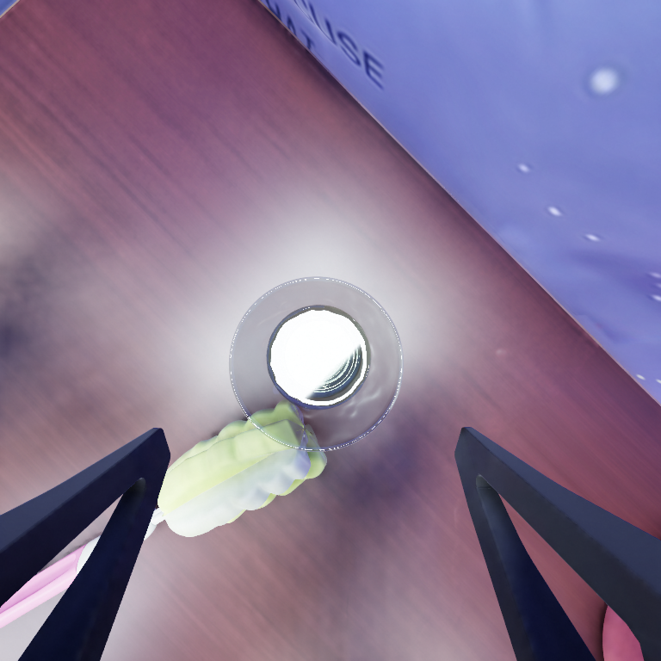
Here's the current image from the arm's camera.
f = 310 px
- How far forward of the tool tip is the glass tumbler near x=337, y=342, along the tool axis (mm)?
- 93 mm.
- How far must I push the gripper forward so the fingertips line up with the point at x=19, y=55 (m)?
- 0.233 m.
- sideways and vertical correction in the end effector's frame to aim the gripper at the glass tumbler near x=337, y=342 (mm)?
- Right: 12 mm and down: 15 mm.
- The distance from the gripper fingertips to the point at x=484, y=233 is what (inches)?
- 8.3 in.
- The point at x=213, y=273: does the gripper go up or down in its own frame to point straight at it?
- Up.
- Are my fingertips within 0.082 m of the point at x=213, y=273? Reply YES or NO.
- NO.
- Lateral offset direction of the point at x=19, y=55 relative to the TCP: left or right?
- Left.
